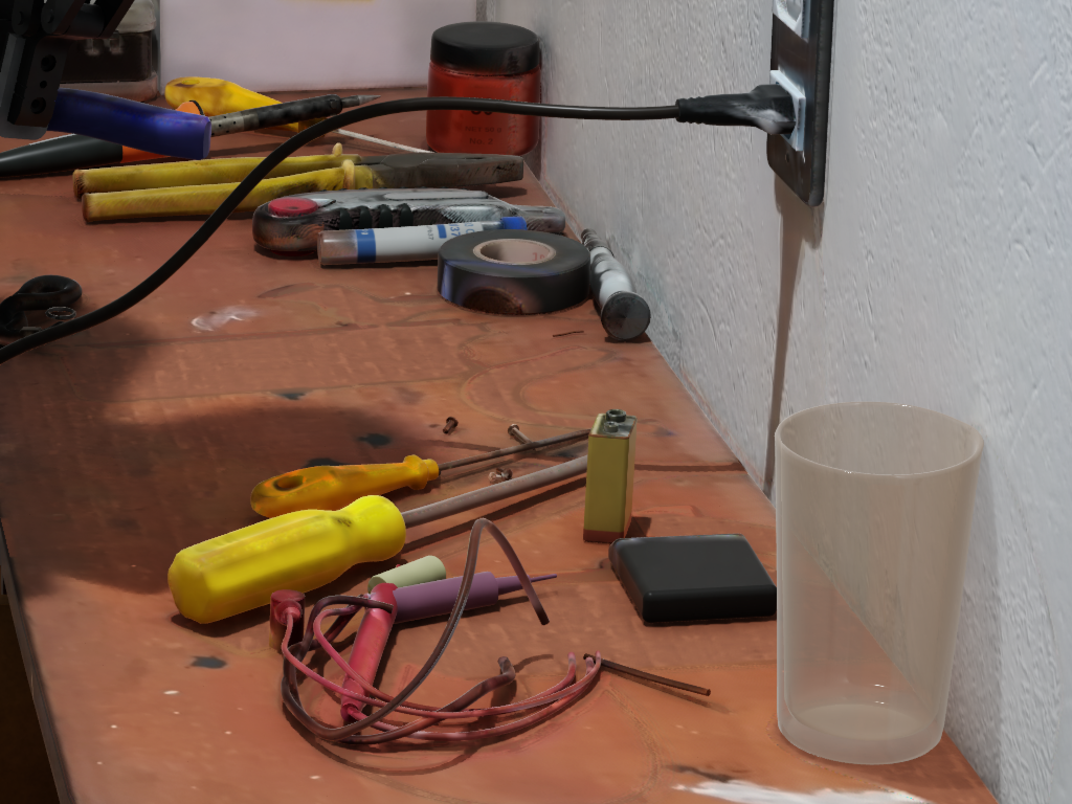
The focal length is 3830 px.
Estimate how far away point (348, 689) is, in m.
1.33
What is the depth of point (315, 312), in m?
1.74
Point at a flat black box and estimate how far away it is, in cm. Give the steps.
Pixel: (701, 582)
Edge pixels: (621, 581), (769, 574)
Apparent size = sqrt((769 - 621)^2 + (581 - 574)^2) = 148 px
Physical size: about 5.6 cm
Distance from the camera = focal length * physical size / apparent size = 3830 * 5.6 / 148 = 144.9 cm
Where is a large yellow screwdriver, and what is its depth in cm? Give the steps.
Pixel: (303, 567)
Edge pixels: (369, 495), (389, 557)
Apparent size = sqrt((389 - 369)^2 + (557 - 495)^2) = 65 px
Physical size: about 2.5 cm
Distance from the camera = focal length * physical size / apparent size = 3830 * 2.5 / 65 = 147.3 cm
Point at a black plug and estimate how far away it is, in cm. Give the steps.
Pixel: (763, 98)
Edge pixels: (679, 109), (794, 109)
Apparent size = 794 - 679 = 115 px
Physical size: about 4.4 cm
Distance from the camera = focal length * physical size / apparent size = 3830 * 4.4 / 115 = 146.5 cm
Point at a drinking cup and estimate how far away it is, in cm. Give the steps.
Pixel: (873, 675)
Edge pixels: (879, 402), (879, 763)
Apparent size = 763 - 402 = 361 px
Physical size: about 12.5 cm
Distance from the camera = focal length * physical size / apparent size = 3830 * 12.5 / 361 = 132.6 cm
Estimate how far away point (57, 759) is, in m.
1.30
